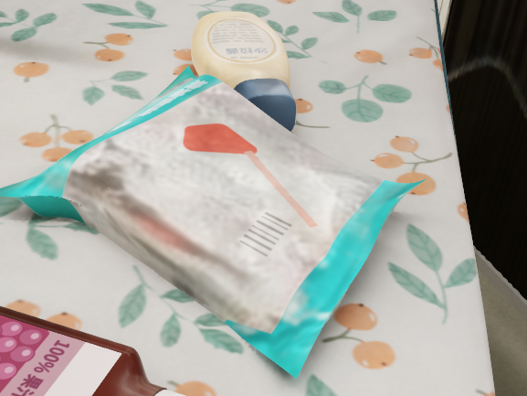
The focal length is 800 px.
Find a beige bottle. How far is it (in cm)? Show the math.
Pixel: (249, 54)
Edges: (190, 48), (285, 51)
Apparent span = √((285 − 190)² + (51 − 48)²) = 95 px
True span ≈ 7.3 cm
Depth = focal length × true span / apparent span = 800 × 7.3 / 95 = 61.5 cm
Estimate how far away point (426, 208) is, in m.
0.55
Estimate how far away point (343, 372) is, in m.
0.43
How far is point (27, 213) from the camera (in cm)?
49.1
